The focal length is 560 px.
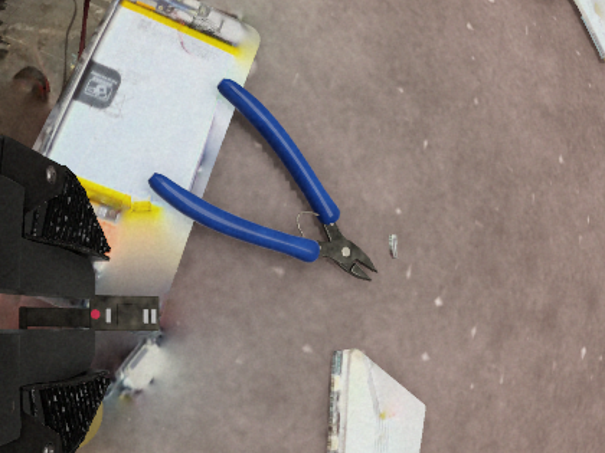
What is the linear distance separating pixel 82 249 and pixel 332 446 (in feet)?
0.537

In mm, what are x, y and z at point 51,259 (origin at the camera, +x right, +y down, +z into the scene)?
(-72, 9, 150)

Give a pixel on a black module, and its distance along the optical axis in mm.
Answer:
(131, 309), 197 mm

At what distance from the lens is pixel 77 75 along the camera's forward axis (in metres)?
0.237

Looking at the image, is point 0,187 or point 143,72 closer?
point 0,187

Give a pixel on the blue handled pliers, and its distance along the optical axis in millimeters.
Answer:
(213,214), 243 millimeters

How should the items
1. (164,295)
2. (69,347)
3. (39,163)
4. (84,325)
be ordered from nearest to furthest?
(39,163) < (69,347) < (84,325) < (164,295)

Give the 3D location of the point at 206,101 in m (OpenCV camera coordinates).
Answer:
(-0.046, -0.060, 0.262)

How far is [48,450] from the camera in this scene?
0.433 ft

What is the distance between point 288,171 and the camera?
0.905 feet

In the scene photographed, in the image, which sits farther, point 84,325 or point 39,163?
point 84,325

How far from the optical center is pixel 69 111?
0.233 metres

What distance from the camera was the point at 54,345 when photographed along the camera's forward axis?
0.149 m

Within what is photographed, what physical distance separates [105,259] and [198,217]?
63 mm

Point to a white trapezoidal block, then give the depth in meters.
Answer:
[368, 401], 0.276 meters

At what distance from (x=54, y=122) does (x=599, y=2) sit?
1.525 feet

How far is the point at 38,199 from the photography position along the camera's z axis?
139mm

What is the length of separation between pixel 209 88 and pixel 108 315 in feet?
0.408

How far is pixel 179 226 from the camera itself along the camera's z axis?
0.812 ft

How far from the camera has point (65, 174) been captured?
0.514ft
